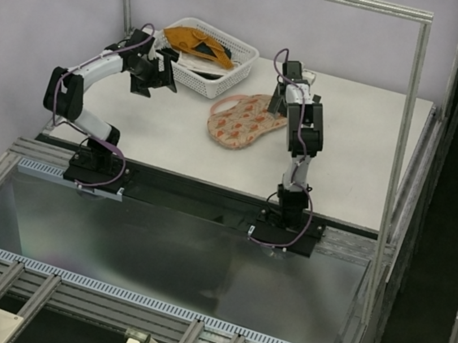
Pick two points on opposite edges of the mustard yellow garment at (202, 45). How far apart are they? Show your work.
Actual span: about 23.5 cm
Opposite edges: (163, 30), (226, 55)
Span in pixels = sqrt((226 - 163)^2 + (55 - 30)^2) = 68 px
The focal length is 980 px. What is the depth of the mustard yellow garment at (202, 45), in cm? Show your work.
Distance = focal length * actual span / span in pixels = 980 * 23.5 / 68 = 338.7 cm
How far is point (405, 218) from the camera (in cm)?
296.3
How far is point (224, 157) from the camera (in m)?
3.06
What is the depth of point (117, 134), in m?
2.92
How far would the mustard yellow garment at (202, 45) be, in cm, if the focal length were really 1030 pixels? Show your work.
Distance = focal length * actual span / span in pixels = 1030 * 23.5 / 68 = 356.0 cm
